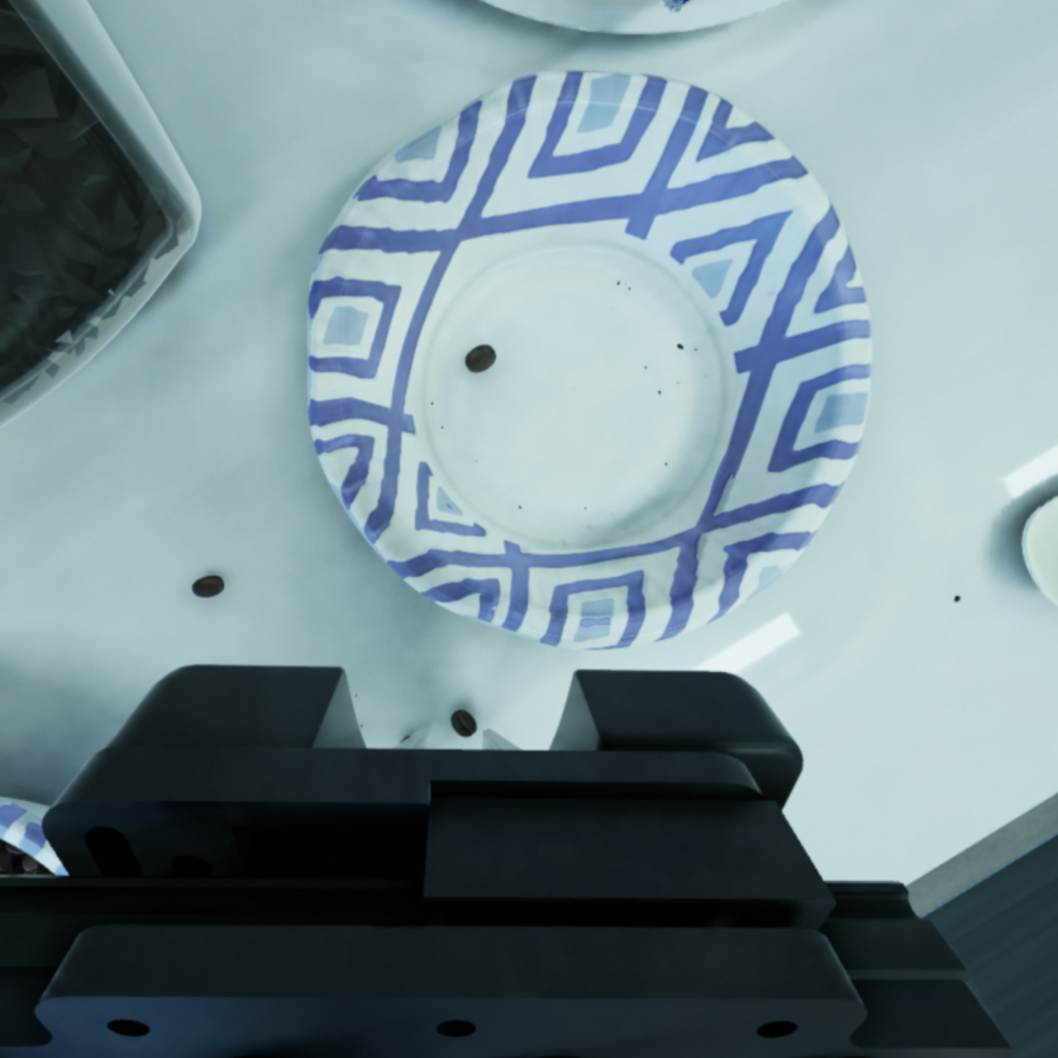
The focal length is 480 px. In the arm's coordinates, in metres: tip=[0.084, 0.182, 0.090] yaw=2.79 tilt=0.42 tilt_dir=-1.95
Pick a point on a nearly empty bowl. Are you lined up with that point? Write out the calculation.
Nearly empty bowl: at (671, 506)
Going straight down, the gripper lands at: (456, 731)
Offset right in the picture ≈ 0.069 m
Offset up in the picture ≈ 0.076 m
Picture right, in the arm's axes = (cos(yaw), sin(yaw)) = (cos(2.79), sin(2.79)) = (-0.939, 0.344)
Picture up, in the arm's axes = (-sin(yaw), cos(yaw)) = (-0.344, -0.939)
Move = offset right × picture right + offset up × picture up = 0.069 × (-0.939, 0.344) + 0.076 × (-0.344, -0.939) = (-0.091, -0.048) m
Target = tip + move = (0.084, 0.182) + (-0.091, -0.048) = (-0.007, 0.134) m
Distance to move = √((-0.091)² + (-0.048)²) = 0.103 m
Lined up (within 0.02 m)? 0.103 ≥ 0.02, so no
